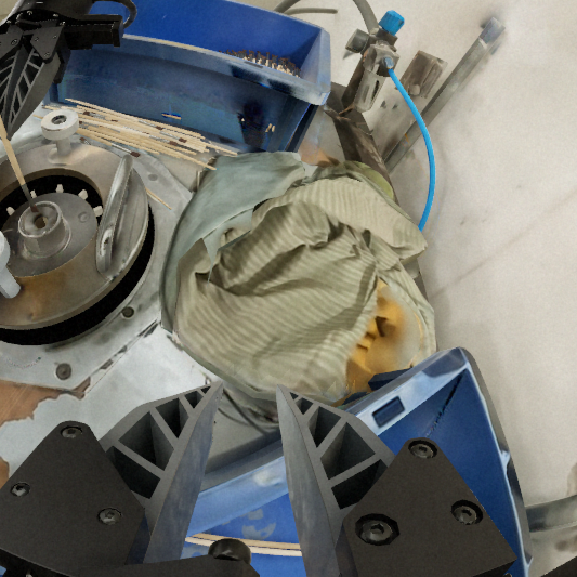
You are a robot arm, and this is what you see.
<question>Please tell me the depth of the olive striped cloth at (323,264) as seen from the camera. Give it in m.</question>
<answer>Its depth is about 0.315 m.</answer>
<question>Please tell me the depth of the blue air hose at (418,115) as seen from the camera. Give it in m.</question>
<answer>Its depth is about 0.381 m.</answer>
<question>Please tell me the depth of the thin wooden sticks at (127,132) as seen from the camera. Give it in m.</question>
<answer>Its depth is about 0.351 m.</answer>
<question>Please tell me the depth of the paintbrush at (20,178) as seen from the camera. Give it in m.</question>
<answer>Its depth is about 0.190 m.</answer>
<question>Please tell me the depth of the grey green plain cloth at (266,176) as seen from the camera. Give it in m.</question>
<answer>Its depth is about 0.360 m.</answer>
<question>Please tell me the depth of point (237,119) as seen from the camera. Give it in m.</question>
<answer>Its depth is about 0.389 m.</answer>
